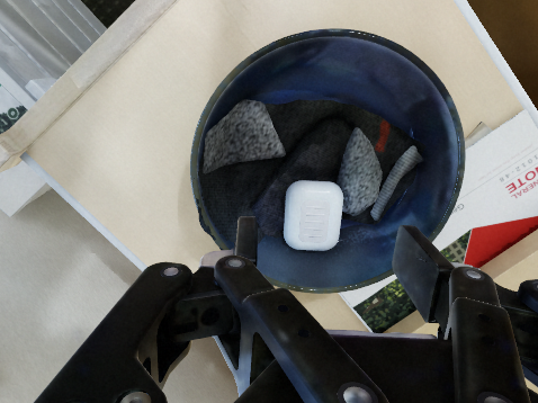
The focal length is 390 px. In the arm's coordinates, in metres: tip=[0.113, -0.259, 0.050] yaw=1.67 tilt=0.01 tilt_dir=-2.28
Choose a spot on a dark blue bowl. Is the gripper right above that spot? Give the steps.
Dark blue bowl: at (338, 56)
Where the gripper would land: (297, 162)
Offset right in the image ≈ 0.021 m
Offset up in the image ≈ 0.077 m
Image right, in the arm's axes = (cos(yaw), sin(yaw)) = (cos(1.67), sin(1.67)) = (-0.099, 0.995)
Image up, in the arm's axes = (-sin(yaw), cos(yaw)) = (-0.995, -0.099)
Move = offset right * image right + offset up * image up = 0.021 * (-0.099, 0.995) + 0.077 * (-0.995, -0.099) = (-0.079, 0.013) m
Target = tip + move = (0.113, -0.259) + (-0.079, 0.013) = (0.034, -0.246) m
Distance to move = sqrt((-0.079)^2 + 0.013^2) = 0.080 m
Lined up (within 0.02 m)? 0.080 >= 0.02, so no
